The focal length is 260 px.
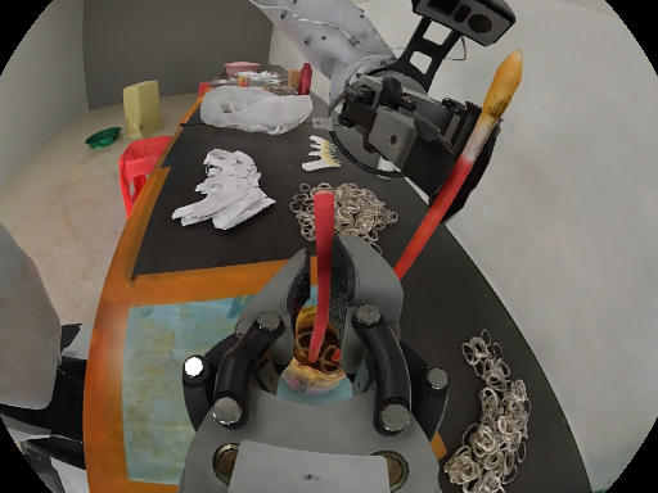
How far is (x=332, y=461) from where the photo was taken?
4.9 centimetres

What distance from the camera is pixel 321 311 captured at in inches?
6.09

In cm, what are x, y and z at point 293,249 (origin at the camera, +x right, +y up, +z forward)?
(-5.1, -0.5, 36.5)

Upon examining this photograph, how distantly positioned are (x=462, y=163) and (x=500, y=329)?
358 mm

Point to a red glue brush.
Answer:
(514, 64)

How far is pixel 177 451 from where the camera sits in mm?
151

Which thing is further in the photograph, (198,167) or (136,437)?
(198,167)

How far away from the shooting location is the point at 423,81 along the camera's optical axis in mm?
180

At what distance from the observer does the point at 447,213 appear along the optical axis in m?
0.108

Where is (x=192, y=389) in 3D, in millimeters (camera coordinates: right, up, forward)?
(-44, -46, 65)

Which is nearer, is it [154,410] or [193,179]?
[154,410]

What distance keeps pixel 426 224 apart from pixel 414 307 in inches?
9.93

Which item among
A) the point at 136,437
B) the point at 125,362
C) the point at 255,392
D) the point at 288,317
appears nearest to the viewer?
the point at 255,392

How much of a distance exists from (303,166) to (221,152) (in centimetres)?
18.5

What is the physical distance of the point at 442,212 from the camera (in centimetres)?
9.9

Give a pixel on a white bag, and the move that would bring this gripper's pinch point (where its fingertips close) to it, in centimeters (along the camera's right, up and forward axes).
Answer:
(240,114), offset (-23.7, 36.3, 47.5)

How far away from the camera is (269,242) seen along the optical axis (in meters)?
0.368

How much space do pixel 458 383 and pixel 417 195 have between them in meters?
0.420

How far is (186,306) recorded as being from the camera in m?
0.266
